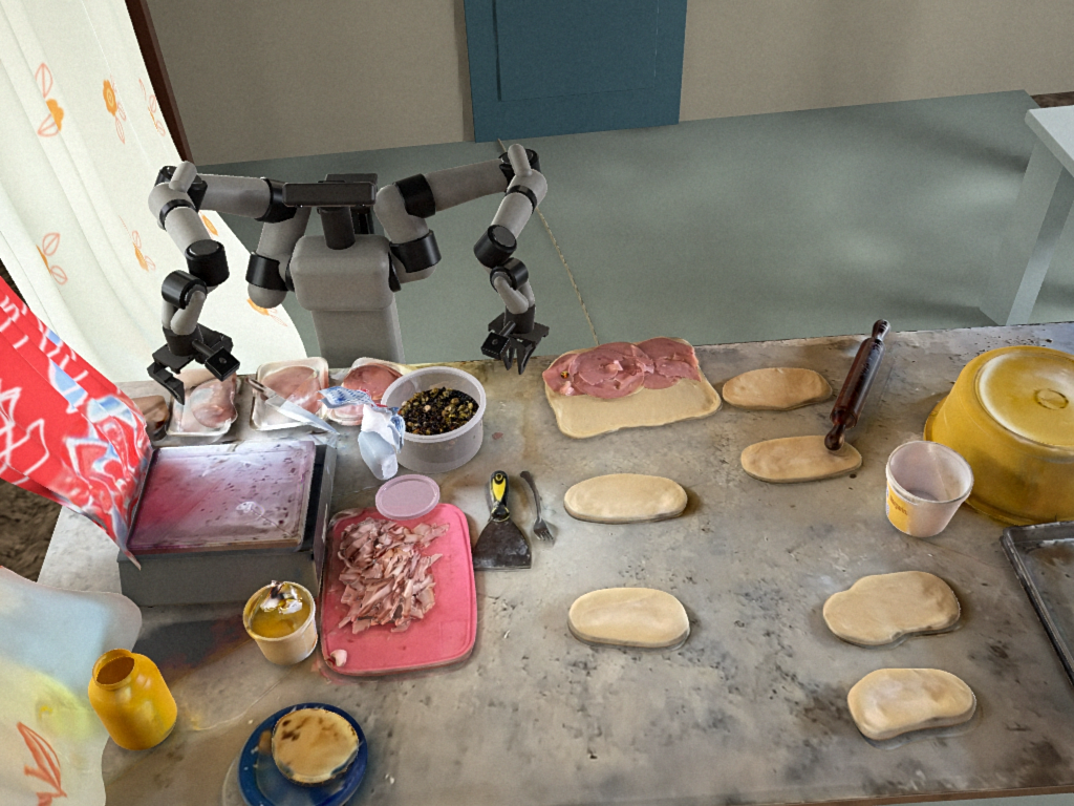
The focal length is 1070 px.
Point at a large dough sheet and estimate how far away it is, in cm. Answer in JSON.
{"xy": [601, 415], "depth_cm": 211.5}
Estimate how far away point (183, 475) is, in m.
1.884
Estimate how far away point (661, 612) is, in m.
1.776
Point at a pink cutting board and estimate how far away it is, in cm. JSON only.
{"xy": [419, 651], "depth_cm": 173.5}
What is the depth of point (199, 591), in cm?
179.9
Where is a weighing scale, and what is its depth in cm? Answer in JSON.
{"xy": [224, 510], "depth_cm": 182.5}
